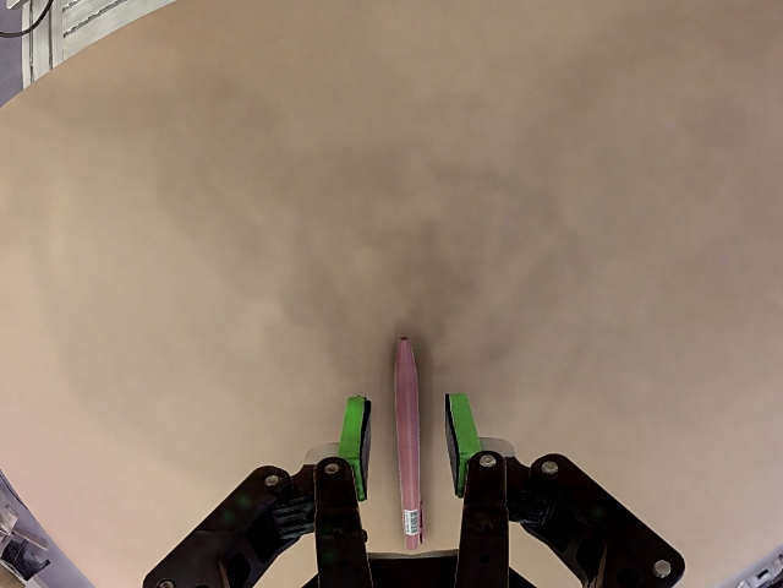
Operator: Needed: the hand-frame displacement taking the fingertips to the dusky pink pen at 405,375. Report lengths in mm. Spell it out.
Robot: Left: one millimetre, up: fourteen millimetres, forward: ten millimetres.
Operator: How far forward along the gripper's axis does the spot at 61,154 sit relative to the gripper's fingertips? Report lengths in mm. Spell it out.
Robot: Twenty millimetres.
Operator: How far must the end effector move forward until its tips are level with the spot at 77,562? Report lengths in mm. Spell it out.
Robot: Eighteen millimetres.
